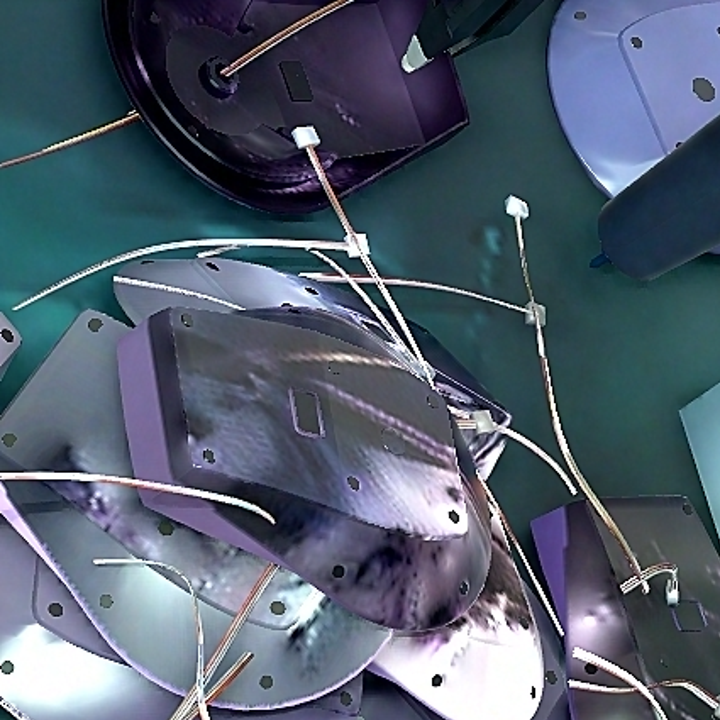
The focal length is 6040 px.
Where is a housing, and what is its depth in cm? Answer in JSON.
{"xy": [204, 393], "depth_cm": 183.7}
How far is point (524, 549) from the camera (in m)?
2.034
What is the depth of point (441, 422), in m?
1.908
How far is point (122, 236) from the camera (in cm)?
197.1
